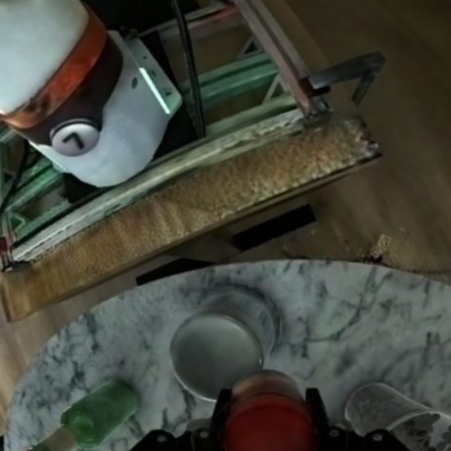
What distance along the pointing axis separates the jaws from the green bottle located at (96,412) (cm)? Measured along the approach axis, the fingertips are short of the green bottle located at (96,412) by 5.4 cm.
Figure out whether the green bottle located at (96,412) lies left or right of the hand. To reach the green bottle located at (96,412), the hand has to go left.
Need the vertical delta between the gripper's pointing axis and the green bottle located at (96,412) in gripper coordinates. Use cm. To line the gripper up with the green bottle located at (96,412) in its own frame, it must move 7.6 cm down.
